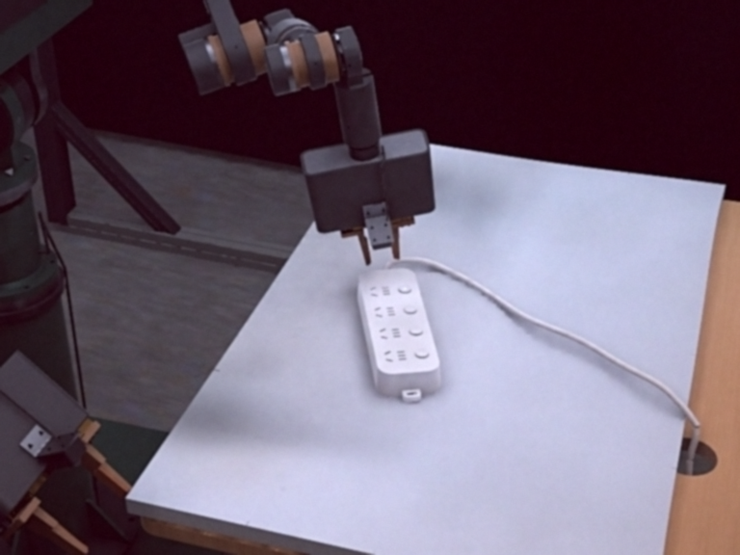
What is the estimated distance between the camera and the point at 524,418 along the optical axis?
1357mm

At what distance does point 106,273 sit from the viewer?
2.889 m

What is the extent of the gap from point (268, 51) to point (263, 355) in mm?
339

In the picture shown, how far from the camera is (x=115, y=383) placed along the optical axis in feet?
8.379

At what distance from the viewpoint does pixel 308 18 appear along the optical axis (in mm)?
3018

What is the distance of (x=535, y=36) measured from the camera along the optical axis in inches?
110.63

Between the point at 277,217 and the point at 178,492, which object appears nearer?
the point at 178,492

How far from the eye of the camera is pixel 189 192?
3194mm

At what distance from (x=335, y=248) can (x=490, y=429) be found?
1.287ft

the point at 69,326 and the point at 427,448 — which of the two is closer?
the point at 427,448

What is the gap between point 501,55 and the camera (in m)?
2.873

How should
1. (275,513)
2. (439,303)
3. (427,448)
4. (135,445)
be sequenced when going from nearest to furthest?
(275,513), (427,448), (439,303), (135,445)

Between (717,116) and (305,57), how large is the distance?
166.7 cm

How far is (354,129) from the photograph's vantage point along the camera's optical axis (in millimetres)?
1405

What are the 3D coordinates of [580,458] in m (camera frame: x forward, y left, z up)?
(1.305, -0.212, -0.182)

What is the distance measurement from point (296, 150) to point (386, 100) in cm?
29.9

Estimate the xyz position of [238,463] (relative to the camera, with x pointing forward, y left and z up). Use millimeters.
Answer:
(1299, 132, -186)

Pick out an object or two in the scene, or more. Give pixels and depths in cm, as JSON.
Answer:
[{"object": "white power strip", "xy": [403, 363], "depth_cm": 138.5}, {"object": "white power cord", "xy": [632, 371], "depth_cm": 139.4}]
